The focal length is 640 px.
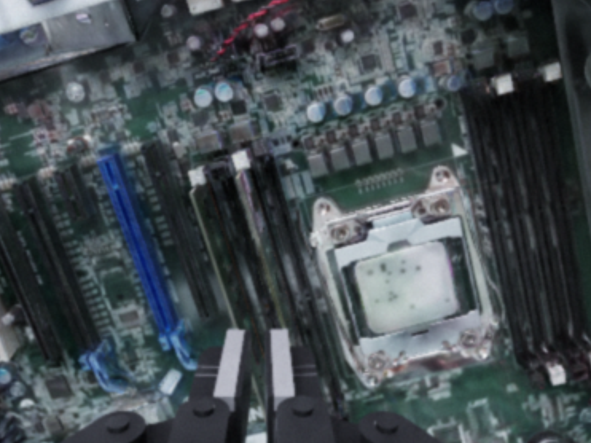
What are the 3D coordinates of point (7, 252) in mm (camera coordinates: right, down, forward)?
(-132, 14, 289)

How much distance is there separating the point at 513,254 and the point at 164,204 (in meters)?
0.166

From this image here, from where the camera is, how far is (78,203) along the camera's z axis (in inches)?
11.14

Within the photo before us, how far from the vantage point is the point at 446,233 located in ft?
0.969

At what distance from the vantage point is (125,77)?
0.909 feet

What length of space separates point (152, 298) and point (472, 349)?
0.521 ft

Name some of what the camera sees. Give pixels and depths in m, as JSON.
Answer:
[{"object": "ram stick", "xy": [274, 279], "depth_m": 0.283}, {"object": "silver cpu chip", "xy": [430, 294], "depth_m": 0.305}]

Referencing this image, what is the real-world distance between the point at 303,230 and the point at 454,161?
0.076 metres

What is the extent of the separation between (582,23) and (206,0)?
15.7 centimetres

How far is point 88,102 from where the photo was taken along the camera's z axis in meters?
0.280

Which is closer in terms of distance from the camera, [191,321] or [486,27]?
[486,27]

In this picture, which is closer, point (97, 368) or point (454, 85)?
point (454, 85)

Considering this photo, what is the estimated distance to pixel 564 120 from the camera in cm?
29.0

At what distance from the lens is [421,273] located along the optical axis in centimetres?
30.1

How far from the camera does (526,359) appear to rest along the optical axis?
12.34 inches

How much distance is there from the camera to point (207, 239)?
26.7 cm

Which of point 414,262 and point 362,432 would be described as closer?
point 362,432

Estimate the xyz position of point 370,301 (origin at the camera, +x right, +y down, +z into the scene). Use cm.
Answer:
(3.5, 3.8, 30.5)
